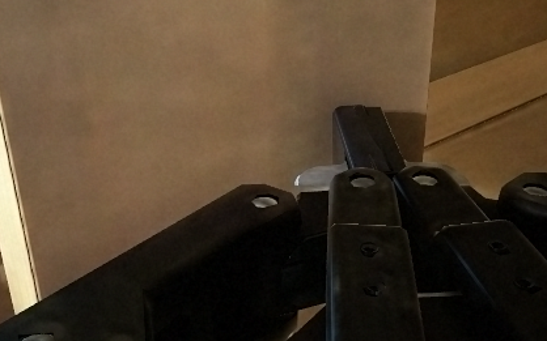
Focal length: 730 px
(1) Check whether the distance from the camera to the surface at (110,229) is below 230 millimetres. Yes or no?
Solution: Yes.
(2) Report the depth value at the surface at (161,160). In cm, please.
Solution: Roughly 14.9 centimetres.
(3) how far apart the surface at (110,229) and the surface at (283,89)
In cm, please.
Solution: Roughly 4.9 centimetres.
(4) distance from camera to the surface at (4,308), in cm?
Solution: Roughly 35.6 centimetres.
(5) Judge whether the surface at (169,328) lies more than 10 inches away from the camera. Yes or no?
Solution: No.
